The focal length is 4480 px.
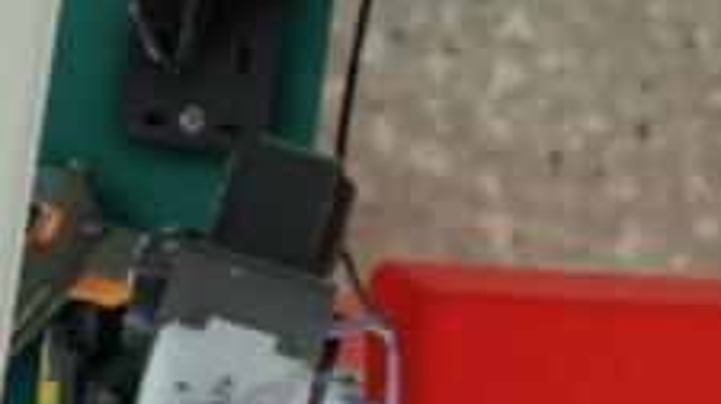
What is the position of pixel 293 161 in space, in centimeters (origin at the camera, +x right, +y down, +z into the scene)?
(-2.8, -1.7, 186.9)

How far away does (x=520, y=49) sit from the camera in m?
2.874

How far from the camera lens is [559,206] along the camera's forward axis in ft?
9.357

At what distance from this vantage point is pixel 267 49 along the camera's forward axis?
6.877ft

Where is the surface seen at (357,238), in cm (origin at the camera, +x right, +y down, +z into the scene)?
(-0.2, 2.3, 283.9)

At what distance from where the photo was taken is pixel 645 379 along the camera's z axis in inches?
92.75

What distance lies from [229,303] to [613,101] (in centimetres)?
112.4

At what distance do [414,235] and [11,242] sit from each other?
1.745 meters

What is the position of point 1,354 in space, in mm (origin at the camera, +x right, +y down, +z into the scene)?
(-88, 37, 1096)

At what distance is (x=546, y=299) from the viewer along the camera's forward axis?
2.363 m

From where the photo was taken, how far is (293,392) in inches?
68.69

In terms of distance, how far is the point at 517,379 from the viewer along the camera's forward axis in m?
2.352

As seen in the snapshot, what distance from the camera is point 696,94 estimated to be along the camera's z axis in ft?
9.432

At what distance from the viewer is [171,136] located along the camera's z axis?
2.084 meters

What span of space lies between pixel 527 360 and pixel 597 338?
0.039 metres
